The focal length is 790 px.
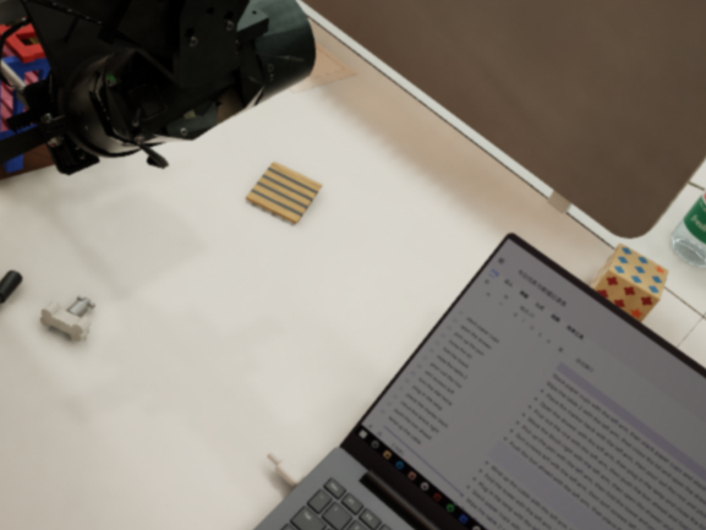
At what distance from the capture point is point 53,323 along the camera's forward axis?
58.7 cm

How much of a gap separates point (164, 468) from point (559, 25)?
60.8cm

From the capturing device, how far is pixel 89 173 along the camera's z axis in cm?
72.7

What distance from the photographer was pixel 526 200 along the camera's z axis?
923mm

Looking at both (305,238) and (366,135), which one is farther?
(366,135)

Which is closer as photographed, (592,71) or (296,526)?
(296,526)

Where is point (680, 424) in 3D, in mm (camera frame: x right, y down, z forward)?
(229, 111, 552)

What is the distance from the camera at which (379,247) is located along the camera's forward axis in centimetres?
78.0

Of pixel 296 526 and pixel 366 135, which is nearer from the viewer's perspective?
pixel 296 526

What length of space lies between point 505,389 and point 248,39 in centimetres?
31.2

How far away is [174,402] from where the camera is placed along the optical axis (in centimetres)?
58.2

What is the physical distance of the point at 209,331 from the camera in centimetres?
63.9

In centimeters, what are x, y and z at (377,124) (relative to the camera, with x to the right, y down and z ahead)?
(2.9, -16.8, 94.0)

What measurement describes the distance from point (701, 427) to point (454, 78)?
539 millimetres

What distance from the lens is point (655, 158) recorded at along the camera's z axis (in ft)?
2.712

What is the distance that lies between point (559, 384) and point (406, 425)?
0.115m

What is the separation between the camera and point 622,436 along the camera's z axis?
556mm
